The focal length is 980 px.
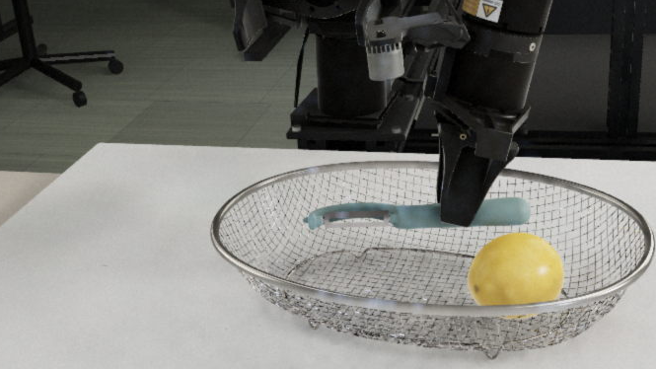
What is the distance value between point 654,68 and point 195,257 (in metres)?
0.681

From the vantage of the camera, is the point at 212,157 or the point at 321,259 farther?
the point at 212,157

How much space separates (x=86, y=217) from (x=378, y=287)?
30.7 cm

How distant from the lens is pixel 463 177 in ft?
2.260

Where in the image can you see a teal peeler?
[346,210]

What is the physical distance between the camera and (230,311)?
72.5 cm

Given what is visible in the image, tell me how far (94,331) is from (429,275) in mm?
255

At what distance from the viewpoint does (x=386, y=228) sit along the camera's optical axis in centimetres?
82.9

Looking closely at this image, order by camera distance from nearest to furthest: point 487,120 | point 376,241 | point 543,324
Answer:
1. point 487,120
2. point 543,324
3. point 376,241

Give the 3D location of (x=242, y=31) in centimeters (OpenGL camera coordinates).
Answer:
(-7.2, 12.9, -82.3)

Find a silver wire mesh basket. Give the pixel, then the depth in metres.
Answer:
(620, 285), 0.594 metres

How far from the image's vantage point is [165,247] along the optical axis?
0.825 meters

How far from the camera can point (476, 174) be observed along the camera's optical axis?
27.08 inches

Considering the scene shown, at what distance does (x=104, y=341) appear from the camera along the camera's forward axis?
69.9cm

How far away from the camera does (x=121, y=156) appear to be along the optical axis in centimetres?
101.8

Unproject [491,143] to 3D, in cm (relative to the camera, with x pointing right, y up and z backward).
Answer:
(10.2, 2.6, -61.2)

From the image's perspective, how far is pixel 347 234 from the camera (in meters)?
0.824

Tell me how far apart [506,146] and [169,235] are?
0.348 m

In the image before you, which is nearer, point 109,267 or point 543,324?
point 543,324
